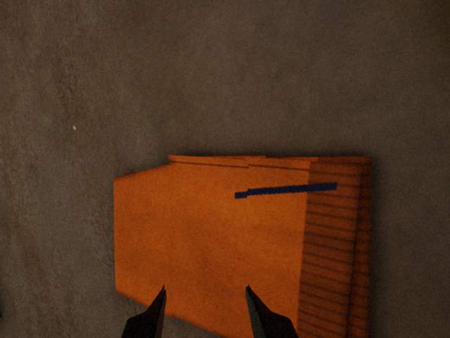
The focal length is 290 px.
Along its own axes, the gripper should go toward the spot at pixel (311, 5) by 7.7 cm right and 16.8 cm up.
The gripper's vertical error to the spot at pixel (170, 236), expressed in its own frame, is 2.1 cm down.
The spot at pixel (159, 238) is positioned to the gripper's left.
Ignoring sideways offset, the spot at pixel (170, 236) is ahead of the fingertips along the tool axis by 11.5 cm.
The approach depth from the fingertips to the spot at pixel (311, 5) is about 8.7 cm.
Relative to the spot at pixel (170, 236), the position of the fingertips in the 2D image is lower.
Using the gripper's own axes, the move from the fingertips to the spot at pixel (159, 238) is 4.0 cm left, 2.6 cm down and 12.1 cm forward.
